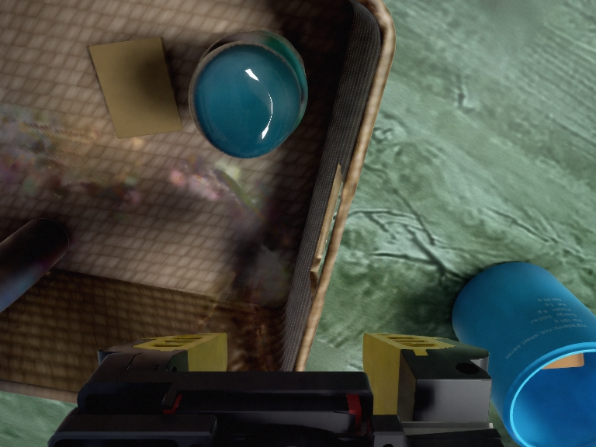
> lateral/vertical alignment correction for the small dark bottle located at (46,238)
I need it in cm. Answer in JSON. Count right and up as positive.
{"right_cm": -18, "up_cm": 1}
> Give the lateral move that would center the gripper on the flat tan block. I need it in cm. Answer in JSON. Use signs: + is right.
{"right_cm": -11}
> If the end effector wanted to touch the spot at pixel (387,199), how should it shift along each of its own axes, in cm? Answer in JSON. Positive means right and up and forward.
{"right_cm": 7, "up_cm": 3, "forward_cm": 19}
